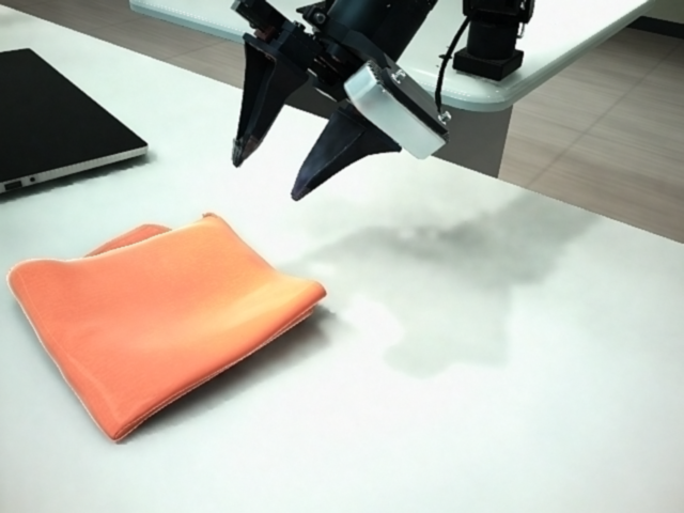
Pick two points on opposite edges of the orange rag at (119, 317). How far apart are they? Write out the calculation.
True span ≈ 15.5 cm
Edge pixels: (53, 361), (241, 238)
Span in pixels = sqrt((241 - 53)^2 + (361 - 238)^2) = 225 px
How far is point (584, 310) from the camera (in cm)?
45.3
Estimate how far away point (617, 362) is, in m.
0.411
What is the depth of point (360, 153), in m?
0.462
